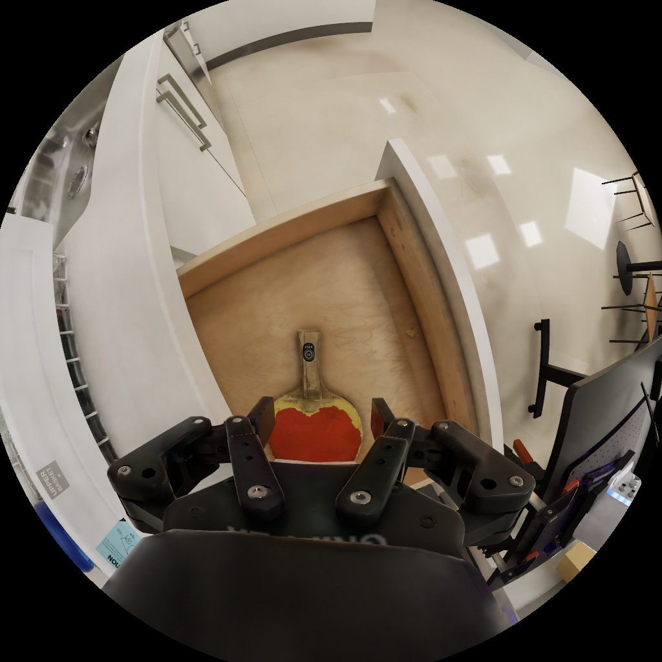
Input: Give me the depth of the spot at [129, 421]. Measure in millimetres.
Output: ~185 millimetres.
Input: How much is the distance from the spot at [273, 180] to the spot at [328, 398]? Measure in millimetres.
Output: ~1080 millimetres.
Input: What is the true 3D distance from the spot at [129, 421] to the spot at [176, 452]? Measure in millimetres.
Output: ~205 millimetres.
Input: Does the spot at [176, 452] appear deeper in the image than the spot at [273, 180]?
Output: Nope.
Input: What is the distance between the camera and the spot at [291, 425]? Measure in millimetres.
Output: ~339 millimetres.
Input: How far does the spot at [384, 390] sit from the spot at [396, 292]? Measure in millimetres.
Output: ~147 millimetres.
